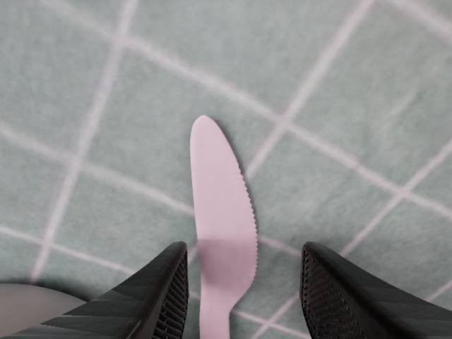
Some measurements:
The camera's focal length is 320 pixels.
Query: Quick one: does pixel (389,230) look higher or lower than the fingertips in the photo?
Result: Higher
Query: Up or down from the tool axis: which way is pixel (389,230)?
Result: Up
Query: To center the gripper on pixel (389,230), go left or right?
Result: Right
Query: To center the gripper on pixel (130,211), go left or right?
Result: Left
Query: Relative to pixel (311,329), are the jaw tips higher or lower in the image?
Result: Higher
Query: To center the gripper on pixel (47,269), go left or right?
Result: Left
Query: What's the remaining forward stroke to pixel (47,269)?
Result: About 0.013 metres
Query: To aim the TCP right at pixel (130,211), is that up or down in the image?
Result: Up
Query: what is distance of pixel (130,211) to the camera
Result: About 0.106 metres
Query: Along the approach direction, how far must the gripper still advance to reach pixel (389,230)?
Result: About 0.008 metres
